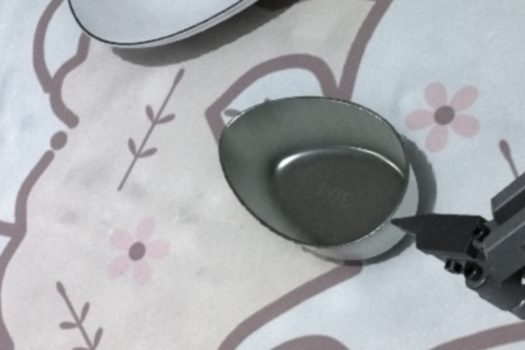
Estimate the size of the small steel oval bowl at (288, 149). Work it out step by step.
Physical size ≈ 11.9 cm
Edges: (222, 130), (416, 210)
Size in pixels = √((416 - 222)² + (210 - 130)²) = 210 px
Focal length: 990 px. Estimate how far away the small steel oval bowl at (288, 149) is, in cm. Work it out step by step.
Depth = focal length × physical size / size in pixels = 990 × 11.9 / 210 = 56.1 cm
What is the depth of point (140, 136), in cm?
63.8
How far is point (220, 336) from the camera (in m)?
0.57
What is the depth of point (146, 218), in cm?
61.7
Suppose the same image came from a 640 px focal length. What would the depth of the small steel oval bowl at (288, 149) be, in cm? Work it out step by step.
Depth = focal length × physical size / size in pixels = 640 × 11.9 / 210 = 36.3 cm
